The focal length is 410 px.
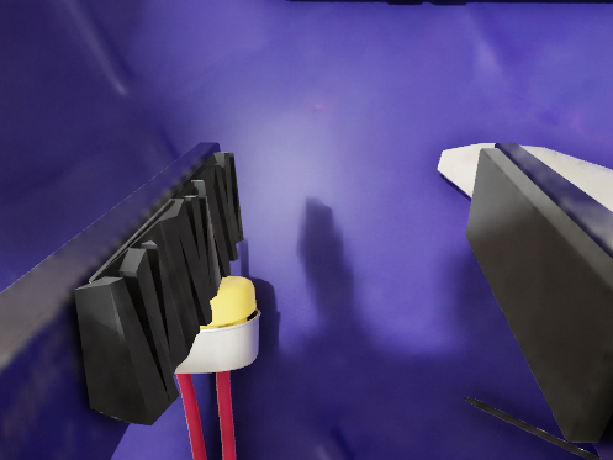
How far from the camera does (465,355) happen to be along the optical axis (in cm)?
12.9

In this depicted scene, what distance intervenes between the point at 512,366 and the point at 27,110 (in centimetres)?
18.3

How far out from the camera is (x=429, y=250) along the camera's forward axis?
0.428 ft

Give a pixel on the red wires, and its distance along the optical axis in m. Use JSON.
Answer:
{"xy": [227, 438], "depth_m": 0.125}

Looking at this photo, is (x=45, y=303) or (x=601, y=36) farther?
(x=601, y=36)

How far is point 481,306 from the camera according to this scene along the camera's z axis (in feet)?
0.422

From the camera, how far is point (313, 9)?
5.30 inches

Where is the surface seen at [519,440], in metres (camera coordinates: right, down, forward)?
(0.069, 0.068, 0.127)

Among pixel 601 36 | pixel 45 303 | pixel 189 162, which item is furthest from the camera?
pixel 601 36

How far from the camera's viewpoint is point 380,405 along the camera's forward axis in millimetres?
133

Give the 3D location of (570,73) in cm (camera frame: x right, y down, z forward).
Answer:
(8.2, -4.8, 12.4)

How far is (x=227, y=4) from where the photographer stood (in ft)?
0.454

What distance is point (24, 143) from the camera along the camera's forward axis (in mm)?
148

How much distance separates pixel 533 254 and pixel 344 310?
0.087m

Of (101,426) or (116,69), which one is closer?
(101,426)

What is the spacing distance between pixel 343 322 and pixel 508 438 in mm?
65

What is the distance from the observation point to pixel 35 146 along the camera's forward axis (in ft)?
0.485

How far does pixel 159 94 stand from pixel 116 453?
124 mm
